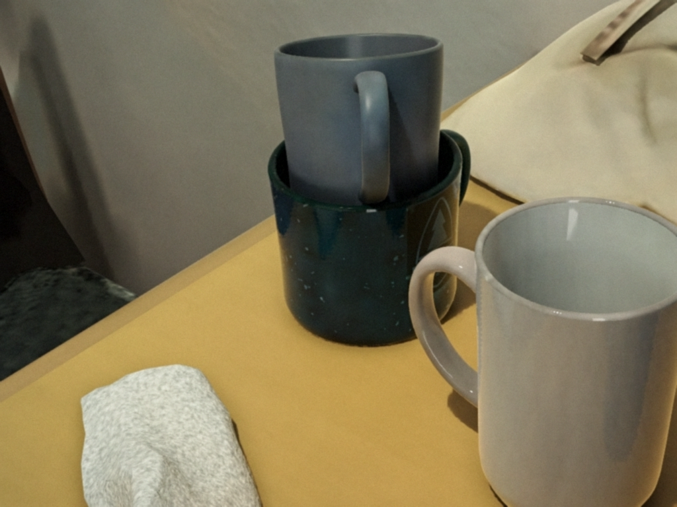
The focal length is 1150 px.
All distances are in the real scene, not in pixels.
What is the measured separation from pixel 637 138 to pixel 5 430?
0.40m

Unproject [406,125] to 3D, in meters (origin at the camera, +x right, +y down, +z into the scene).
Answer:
(0.034, -0.064, 0.568)

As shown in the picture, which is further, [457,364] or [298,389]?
[298,389]

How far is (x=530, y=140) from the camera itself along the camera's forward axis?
2.385ft

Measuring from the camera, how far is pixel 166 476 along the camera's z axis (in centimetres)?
48.6

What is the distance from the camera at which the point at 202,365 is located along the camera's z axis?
2.018 feet

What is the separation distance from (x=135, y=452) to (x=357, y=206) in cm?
16.1

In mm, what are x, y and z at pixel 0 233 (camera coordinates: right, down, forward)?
(-364, -22, 1232)

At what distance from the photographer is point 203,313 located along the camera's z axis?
65.5 cm

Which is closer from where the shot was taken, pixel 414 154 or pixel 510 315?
pixel 510 315

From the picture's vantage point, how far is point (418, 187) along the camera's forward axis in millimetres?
586

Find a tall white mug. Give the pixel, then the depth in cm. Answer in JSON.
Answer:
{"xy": [572, 429], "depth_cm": 46.2}

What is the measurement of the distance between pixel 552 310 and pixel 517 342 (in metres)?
0.03

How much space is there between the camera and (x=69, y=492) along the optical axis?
0.54 meters

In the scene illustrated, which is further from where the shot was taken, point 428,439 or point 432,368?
point 432,368

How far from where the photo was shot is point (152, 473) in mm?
483

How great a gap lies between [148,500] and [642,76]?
40.4 cm

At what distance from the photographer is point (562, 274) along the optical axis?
0.52 m
